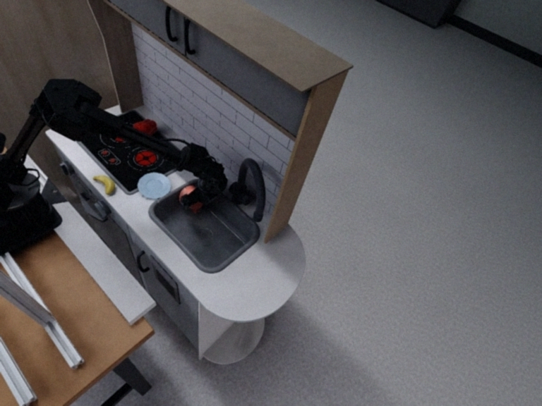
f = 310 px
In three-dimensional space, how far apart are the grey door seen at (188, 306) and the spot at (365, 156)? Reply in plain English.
Approximately 149.5 centimetres.
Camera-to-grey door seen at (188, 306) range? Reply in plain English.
Around 72.5 centimetres.
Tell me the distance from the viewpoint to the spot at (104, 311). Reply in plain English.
About 62.9 centimetres from the camera.
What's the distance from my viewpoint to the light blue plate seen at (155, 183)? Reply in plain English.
Around 78.1 centimetres.
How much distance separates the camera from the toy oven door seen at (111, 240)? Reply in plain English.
Maybe 99.9 centimetres.
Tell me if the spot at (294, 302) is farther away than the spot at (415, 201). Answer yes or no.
no
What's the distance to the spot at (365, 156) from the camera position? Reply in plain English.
189.4 centimetres, roughly.
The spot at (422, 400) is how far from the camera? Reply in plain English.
It's roughly 110.9 centimetres from the lens.
